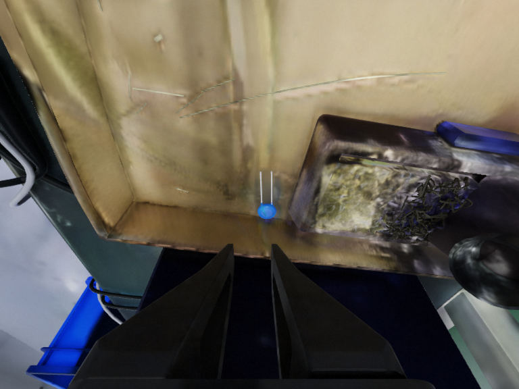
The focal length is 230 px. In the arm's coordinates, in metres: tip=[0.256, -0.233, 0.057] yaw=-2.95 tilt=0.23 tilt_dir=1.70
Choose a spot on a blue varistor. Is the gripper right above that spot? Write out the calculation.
Blue varistor: pixel (270, 210)
Going straight down, the gripper lands at: (255, 197)
Offset right in the image ≈ 0.011 m
Offset up in the image ≈ -0.009 m
Image right, in the arm's axes = (cos(yaw), sin(yaw)) = (cos(-2.95), sin(-2.95)) = (-0.982, -0.190)
Image up, in the arm's axes = (-sin(yaw), cos(yaw)) = (0.190, -0.982)
Move = offset right × image right + offset up × image up = 0.011 × (-0.982, -0.190) + (-0.009) × (0.190, -0.982) = (-0.013, 0.007) m
Target = tip + move = (0.256, -0.233) + (-0.013, 0.007) = (0.243, -0.226) m
Distance to move = √((-0.013)² + 0.007²) = 0.015 m
Lined up (within 0.02 m)? 0.015 < 0.02, so yes
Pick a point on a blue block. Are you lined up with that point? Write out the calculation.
Blue block: pixel (467, 134)
Going straight down, the gripper lands at: (255, 197)
Offset right in the image ≈ 0.105 m
Offset up in the image ≈ 0.056 m
Image right, in the arm's axes = (cos(yaw), sin(yaw)) = (cos(-2.95), sin(-2.95)) = (-0.982, -0.190)
Image up, in the arm's axes = (-sin(yaw), cos(yaw)) = (0.190, -0.982)
Move = offset right × image right + offset up × image up = 0.105 × (-0.982, -0.190) + 0.056 × (0.190, -0.982) = (-0.092, -0.075) m
Target = tip + move = (0.256, -0.233) + (-0.092, -0.075) = (0.164, -0.308) m
Distance to move = √((-0.092)² + (-0.075)²) = 0.119 m
Lined up (within 0.02 m)? 0.119 ≥ 0.02, so no
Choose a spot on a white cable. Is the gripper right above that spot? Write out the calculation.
White cable: pixel (5, 141)
Going straight down, the gripper lands at: (255, 197)
Offset right in the image ≈ -0.139 m
Offset up in the image ≈ 0.044 m
Image right, in the arm's axes = (cos(yaw), sin(yaw)) = (cos(-2.95), sin(-2.95)) = (-0.982, -0.190)
Image up, in the arm's axes = (-sin(yaw), cos(yaw)) = (0.190, -0.982)
Move = offset right × image right + offset up × image up = -0.139 × (-0.982, -0.190) + 0.044 × (0.190, -0.982) = (0.145, -0.017) m
Target = tip + move = (0.256, -0.233) + (0.145, -0.017) = (0.401, -0.250) m
Distance to move = √(0.145² + (-0.017)²) = 0.146 m
Lined up (within 0.02 m)? 0.146 ≥ 0.02, so no
